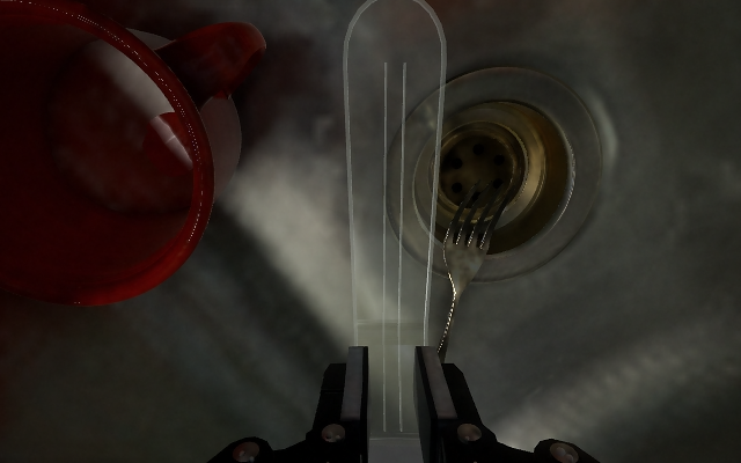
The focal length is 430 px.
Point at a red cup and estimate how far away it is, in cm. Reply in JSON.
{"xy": [37, 210], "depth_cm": 16.3}
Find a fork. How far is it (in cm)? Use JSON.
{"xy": [457, 269], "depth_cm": 23.2}
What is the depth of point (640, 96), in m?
0.210
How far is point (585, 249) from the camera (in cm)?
24.1
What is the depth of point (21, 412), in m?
0.134
